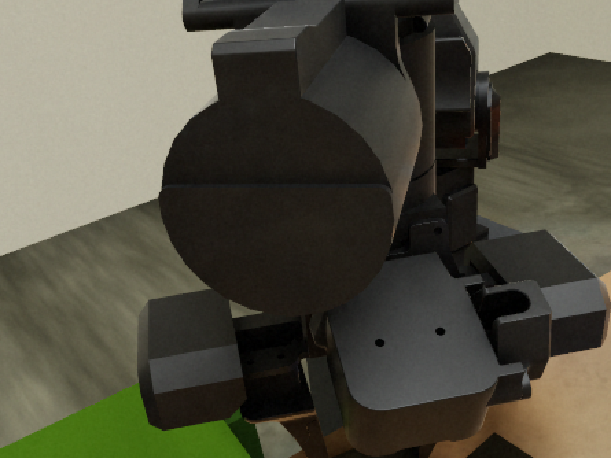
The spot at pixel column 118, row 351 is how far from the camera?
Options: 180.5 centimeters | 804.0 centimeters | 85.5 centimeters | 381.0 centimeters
180.5 centimeters

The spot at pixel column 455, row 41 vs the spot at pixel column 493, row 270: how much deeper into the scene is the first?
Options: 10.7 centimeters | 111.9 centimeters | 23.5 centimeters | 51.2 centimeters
10.7 centimeters

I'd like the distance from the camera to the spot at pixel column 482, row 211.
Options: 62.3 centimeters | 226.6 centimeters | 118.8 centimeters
226.6 centimeters

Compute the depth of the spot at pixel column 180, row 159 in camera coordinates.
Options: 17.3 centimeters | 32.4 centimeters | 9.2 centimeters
17.3 centimeters

